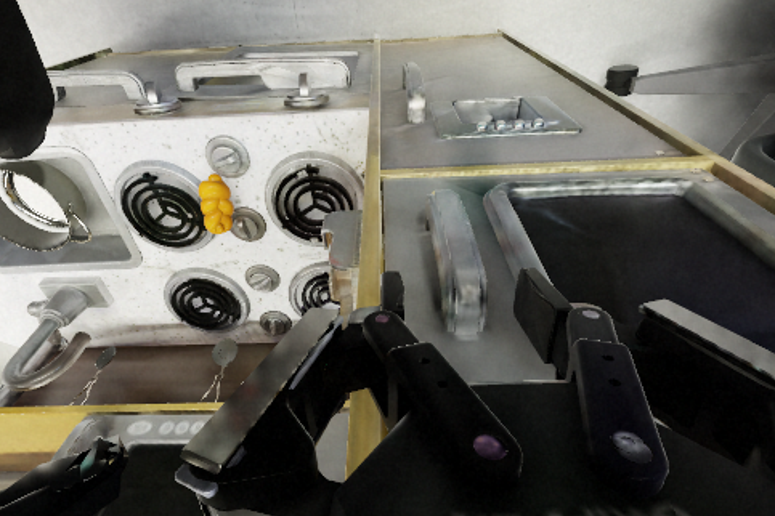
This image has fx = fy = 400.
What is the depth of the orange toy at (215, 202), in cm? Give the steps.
Physical span ~ 7.6 cm
Opposite edges: (210, 175), (222, 233)
Apparent span = sqrt((222 - 210)**2 + (233 - 175)**2) = 59 px
Depth = focal length * physical span / apparent span = 400 * 7.6 / 59 = 51.5 cm
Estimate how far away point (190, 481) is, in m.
0.073
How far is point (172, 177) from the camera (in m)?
0.509
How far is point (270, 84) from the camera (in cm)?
56.0
